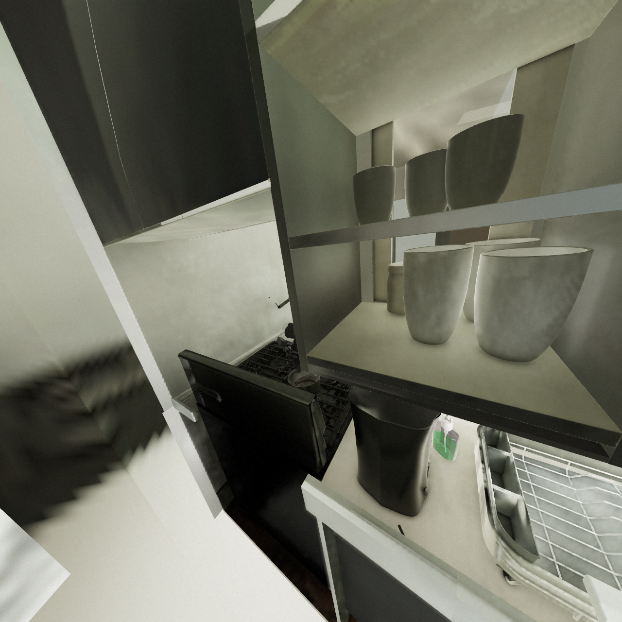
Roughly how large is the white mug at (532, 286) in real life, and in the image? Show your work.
Real span ~ 15.8 cm
Edge pixels: (526, 361), (536, 246)
Apparent span = sqrt((536 - 526)**2 + (361 - 246)**2) = 115 px
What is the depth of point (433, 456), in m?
0.634
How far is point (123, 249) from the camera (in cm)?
81.5
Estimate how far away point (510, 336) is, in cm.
25.2
